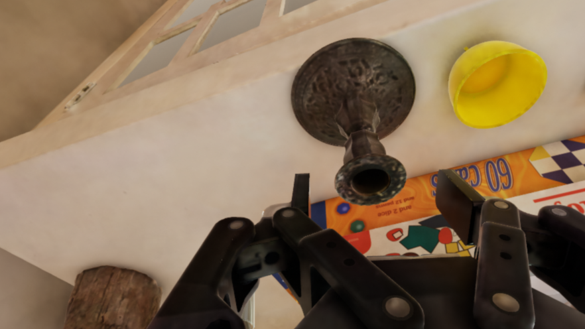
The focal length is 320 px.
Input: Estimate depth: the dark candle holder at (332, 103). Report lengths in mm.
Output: 223 mm
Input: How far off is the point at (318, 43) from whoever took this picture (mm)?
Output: 237 mm
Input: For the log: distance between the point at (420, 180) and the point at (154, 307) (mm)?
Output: 356 mm
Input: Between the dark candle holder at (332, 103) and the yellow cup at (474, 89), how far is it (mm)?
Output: 110 mm
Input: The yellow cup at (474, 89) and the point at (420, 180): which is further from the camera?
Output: the point at (420, 180)
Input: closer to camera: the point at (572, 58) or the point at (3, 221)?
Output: the point at (572, 58)
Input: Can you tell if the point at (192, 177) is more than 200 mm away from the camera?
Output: yes
